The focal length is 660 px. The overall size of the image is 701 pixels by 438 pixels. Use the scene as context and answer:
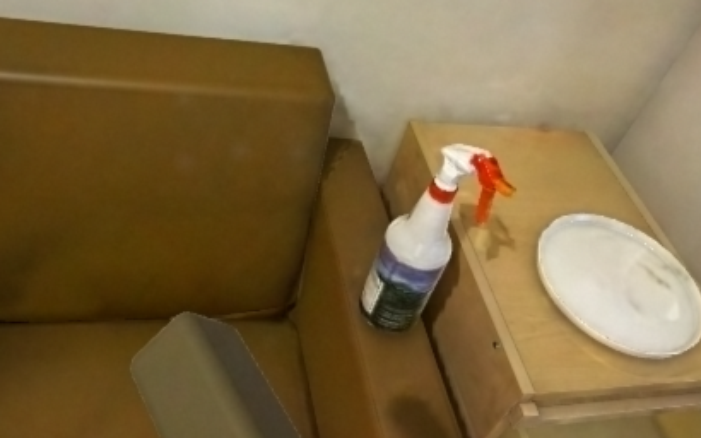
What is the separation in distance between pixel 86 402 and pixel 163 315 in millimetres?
193

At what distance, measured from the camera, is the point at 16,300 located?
1.01 metres

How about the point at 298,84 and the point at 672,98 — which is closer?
the point at 298,84

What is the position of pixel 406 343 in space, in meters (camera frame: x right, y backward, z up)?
(0.075, -0.902, -0.167)

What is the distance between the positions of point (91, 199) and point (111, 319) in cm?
23.9

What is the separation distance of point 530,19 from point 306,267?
0.57 m

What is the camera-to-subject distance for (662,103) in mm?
1286

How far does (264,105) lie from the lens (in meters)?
0.95

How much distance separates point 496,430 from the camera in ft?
3.01

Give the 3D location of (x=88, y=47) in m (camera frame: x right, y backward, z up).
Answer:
(-0.365, -0.909, 0.239)

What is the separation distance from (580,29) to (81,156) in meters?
0.85

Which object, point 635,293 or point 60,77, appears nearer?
point 60,77

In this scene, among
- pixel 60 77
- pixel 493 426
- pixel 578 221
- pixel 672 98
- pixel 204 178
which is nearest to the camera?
pixel 60 77

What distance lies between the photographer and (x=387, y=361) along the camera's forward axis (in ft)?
2.87

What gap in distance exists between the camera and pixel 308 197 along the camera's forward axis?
3.491 feet

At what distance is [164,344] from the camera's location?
0.21 metres

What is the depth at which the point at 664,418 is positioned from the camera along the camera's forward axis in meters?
1.09
